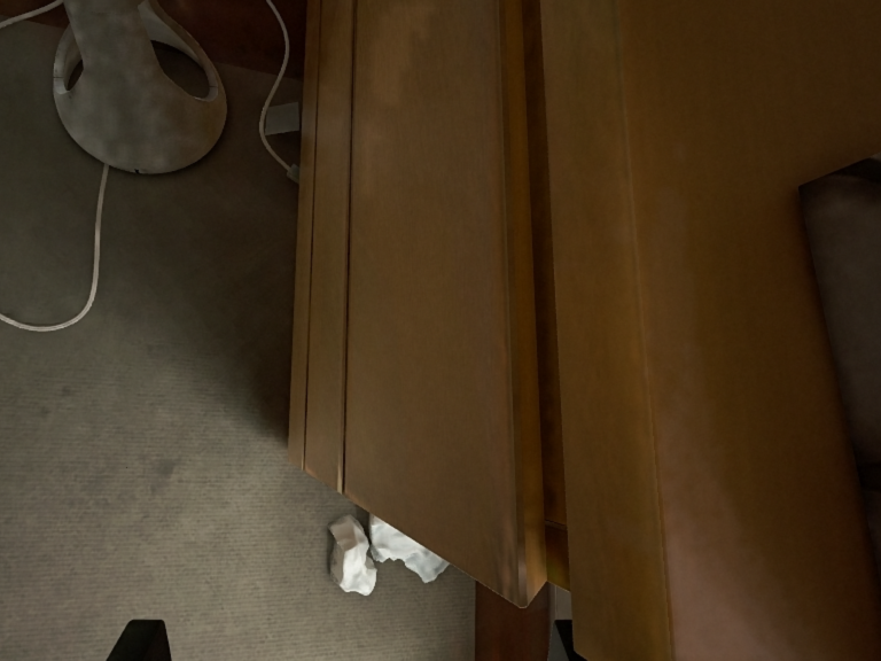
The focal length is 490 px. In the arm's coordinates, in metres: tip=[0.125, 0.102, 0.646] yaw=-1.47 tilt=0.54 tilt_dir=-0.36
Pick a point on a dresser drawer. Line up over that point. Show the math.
Dresser drawer: at (447, 119)
Spot straight below the gripper: (269, 440)
Error right in the image ≈ 0.032 m
Error up in the image ≈ 0.148 m
Image right, in the arm's axes = (cos(yaw), sin(yaw)) = (cos(-1.47), sin(-1.47)) = (0.101, -0.995)
Image up, in the arm's axes = (-sin(yaw), cos(yaw)) = (0.995, 0.101)
Move = error right * image right + error up * image up = 0.032 * (0.101, -0.995) + 0.148 * (0.995, 0.101) = (0.150, -0.017) m
Goal = tip + move = (0.125, 0.102) + (0.150, -0.017) = (0.275, 0.085) m
Length of the move = sqrt(0.150^2 + (-0.017)^2) = 0.151 m
Lined up to begin with (within 0.02 m)? 0.151 >= 0.02, so no
